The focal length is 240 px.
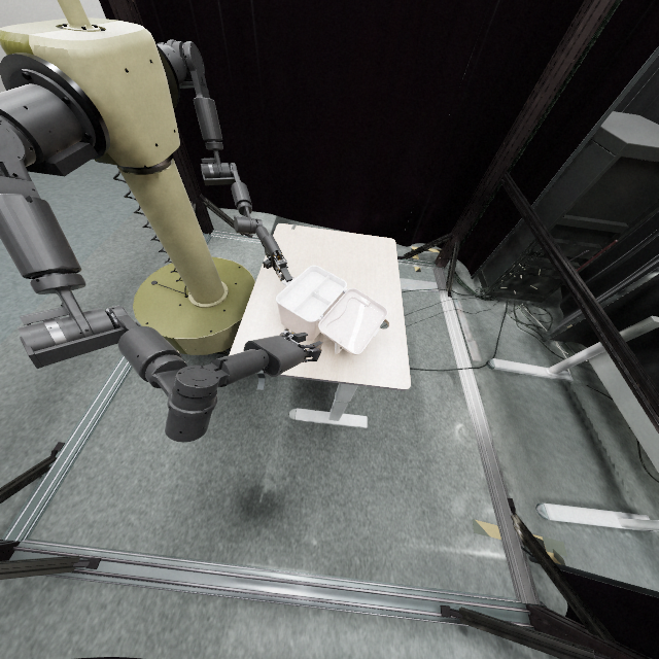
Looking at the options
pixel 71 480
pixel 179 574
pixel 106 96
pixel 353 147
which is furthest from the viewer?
pixel 353 147

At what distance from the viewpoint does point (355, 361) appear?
0.797 meters

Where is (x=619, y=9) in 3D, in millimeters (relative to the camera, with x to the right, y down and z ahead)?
(1245, -1373, 1020)

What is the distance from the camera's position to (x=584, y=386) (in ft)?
5.075

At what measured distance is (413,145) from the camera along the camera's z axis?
1695 millimetres

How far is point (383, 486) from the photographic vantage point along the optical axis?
1139 mm

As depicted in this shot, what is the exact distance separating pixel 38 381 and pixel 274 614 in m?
1.598

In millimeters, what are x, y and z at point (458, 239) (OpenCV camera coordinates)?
(993, -693, 1827)

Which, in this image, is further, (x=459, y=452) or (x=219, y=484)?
(x=459, y=452)

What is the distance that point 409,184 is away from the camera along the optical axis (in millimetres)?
1865

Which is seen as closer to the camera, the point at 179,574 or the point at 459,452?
the point at 179,574

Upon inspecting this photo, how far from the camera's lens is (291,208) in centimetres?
221.2

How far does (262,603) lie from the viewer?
0.895m

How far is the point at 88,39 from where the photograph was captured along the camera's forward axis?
47.1cm

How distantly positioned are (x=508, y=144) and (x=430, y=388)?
1.452 metres

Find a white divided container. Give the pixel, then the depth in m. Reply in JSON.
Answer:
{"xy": [316, 292], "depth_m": 0.817}

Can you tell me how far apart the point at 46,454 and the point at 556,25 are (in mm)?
3170

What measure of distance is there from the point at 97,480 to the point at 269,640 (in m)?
0.950
